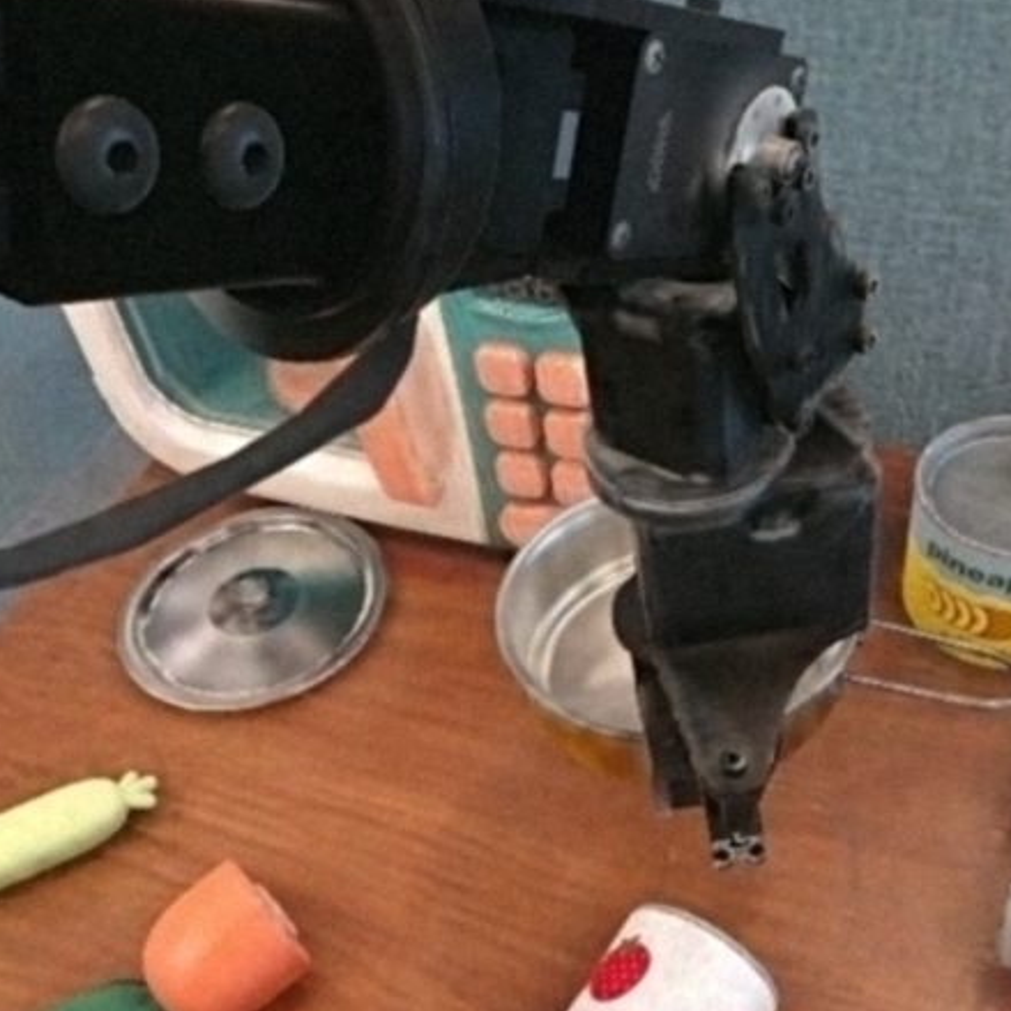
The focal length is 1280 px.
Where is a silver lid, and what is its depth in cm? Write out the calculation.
Position in the image: (270, 602)
Endpoints: (119, 653), (386, 565)
Apparent size = sqrt((386 - 119)^2 + (653 - 565)^2) = 281 px
Real size: about 9.9 cm
Distance = focal length * real size / apparent size = 1280 * 9.9 / 281 = 45.1 cm
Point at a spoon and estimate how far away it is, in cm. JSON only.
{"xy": [42, 821], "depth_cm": 39.5}
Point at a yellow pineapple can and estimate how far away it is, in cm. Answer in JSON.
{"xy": [1000, 569], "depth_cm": 39.4}
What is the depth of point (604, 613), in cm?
37.8
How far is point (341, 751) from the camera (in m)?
0.426
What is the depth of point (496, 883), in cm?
38.8
